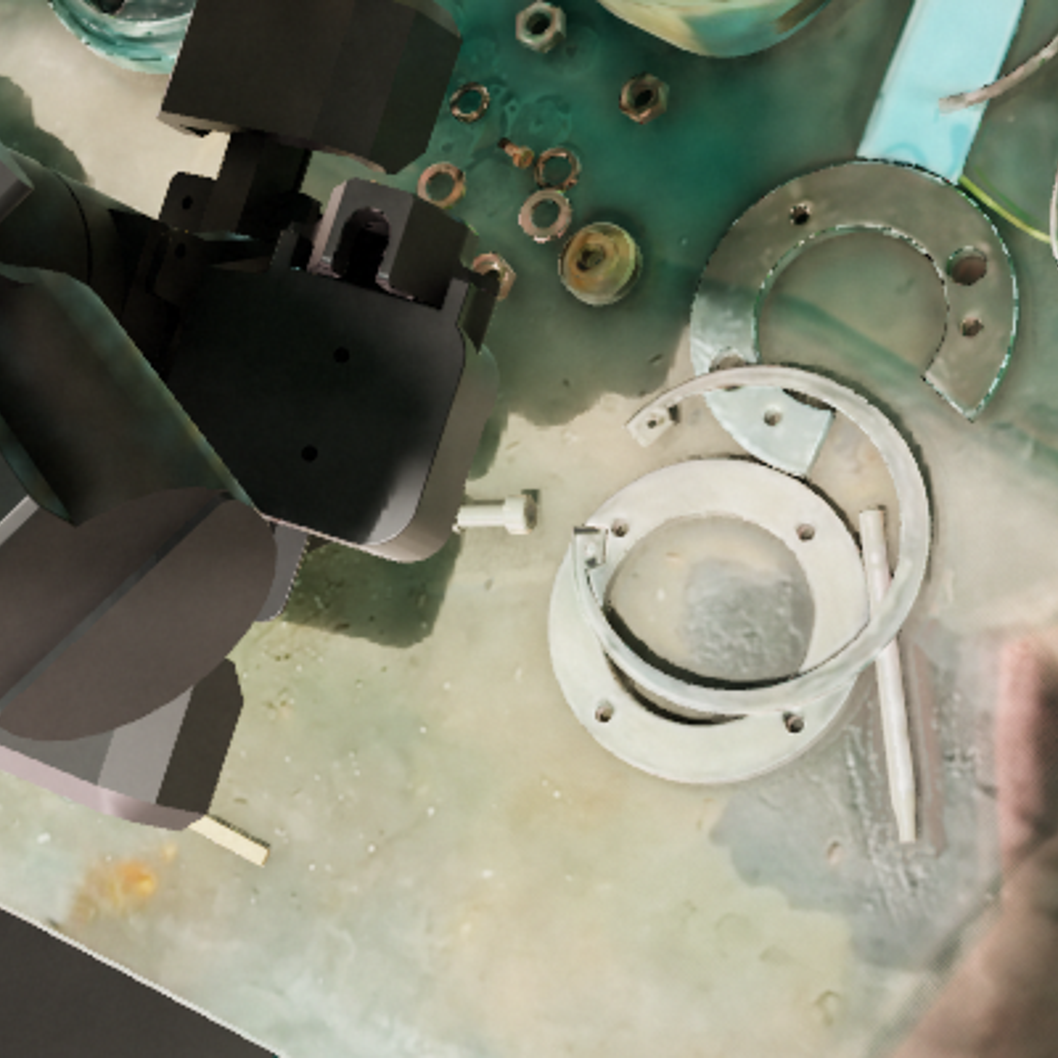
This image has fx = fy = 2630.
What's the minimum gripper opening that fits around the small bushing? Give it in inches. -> To grasp the small bushing, the gripper must open about 0.8 inches.
